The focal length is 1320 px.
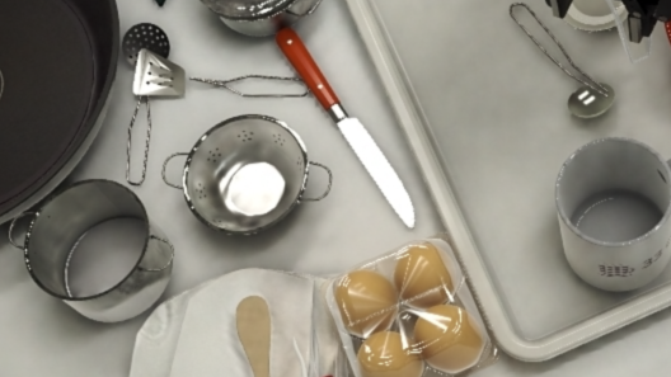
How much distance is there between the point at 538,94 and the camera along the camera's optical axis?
1023 mm

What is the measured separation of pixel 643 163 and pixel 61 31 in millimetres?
518

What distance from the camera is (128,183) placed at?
107.5 cm

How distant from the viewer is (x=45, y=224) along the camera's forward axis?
102.0 centimetres

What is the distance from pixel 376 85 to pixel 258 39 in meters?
0.11

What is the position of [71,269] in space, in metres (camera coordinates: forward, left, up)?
(1.056, 0.206, -0.064)

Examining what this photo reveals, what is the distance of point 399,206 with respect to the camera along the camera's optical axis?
101.3 centimetres

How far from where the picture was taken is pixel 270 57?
3.594ft

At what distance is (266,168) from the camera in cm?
104.6

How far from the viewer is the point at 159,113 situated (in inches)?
43.19

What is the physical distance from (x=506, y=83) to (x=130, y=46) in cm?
31.8

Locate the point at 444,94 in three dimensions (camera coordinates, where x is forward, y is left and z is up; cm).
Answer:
(104.1, -8.6, 7.4)

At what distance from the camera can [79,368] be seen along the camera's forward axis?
1.02 metres
